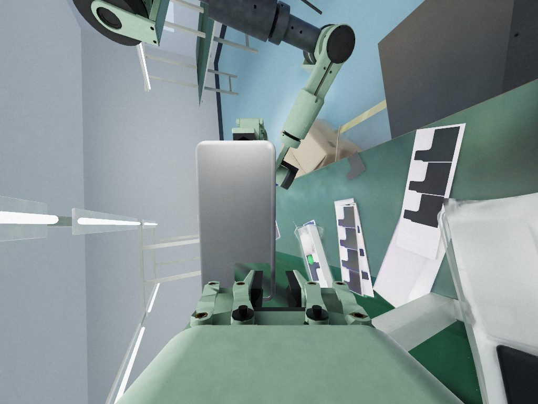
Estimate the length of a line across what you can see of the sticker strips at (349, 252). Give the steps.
Real span ~ 27.1 cm
Edge pixels: (345, 205), (353, 291)
Apparent span = sqrt((353 - 345)**2 + (291 - 205)**2) = 86 px
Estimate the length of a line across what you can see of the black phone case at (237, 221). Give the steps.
Real span ~ 8.0 cm
Edge pixels: (198, 221), (275, 221)
Apparent span = 275 - 198 = 77 px
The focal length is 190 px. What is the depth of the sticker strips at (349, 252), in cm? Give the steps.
Depth = focal length * real span / apparent span = 190 * 27.1 / 86 = 59.9 cm
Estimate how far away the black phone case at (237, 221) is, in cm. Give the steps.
Depth = focal length * real span / apparent span = 190 * 8.0 / 77 = 19.7 cm
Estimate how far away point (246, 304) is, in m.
0.10
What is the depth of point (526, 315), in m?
0.27
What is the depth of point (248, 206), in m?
0.20
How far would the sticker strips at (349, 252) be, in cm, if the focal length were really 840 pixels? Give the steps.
Depth = focal length * real span / apparent span = 840 * 27.1 / 86 = 264.7 cm
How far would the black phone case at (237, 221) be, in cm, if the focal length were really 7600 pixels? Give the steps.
Depth = focal length * real span / apparent span = 7600 * 8.0 / 77 = 789.6 cm
